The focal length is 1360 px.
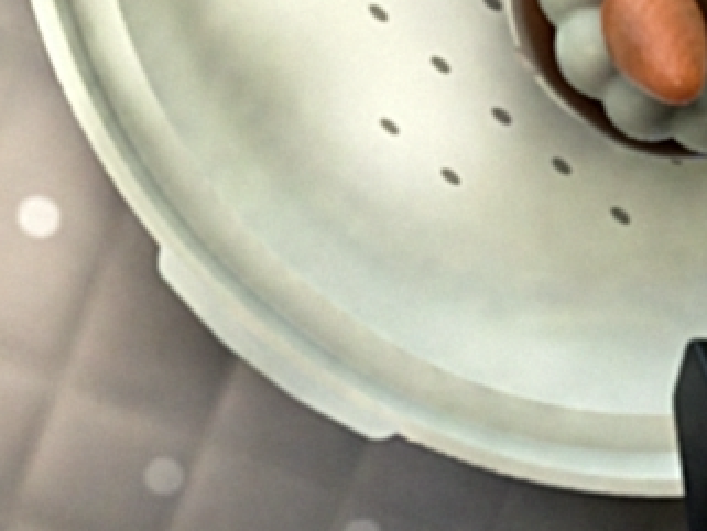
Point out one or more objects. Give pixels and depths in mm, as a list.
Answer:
- cream cake (699, 34): 216 mm

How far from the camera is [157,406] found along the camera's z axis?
0.299 m

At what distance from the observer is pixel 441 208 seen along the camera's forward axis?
0.290 m

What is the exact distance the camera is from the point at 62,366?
0.297 m

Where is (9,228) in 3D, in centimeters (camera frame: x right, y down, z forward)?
(-7.4, -0.8, 29.0)

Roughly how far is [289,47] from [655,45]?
0.092m

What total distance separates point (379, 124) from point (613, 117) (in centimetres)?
6.6

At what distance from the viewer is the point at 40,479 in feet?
0.988

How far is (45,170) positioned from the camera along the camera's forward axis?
0.944 feet

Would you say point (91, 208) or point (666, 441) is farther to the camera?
point (91, 208)

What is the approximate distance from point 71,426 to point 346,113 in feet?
0.302

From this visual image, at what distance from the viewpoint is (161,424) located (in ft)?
0.984

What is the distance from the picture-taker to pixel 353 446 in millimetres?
302

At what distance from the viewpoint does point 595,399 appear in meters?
0.262

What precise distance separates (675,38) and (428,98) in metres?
0.080

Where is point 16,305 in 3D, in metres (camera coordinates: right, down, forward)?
(-0.073, 0.009, 0.293)

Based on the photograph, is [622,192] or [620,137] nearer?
[620,137]
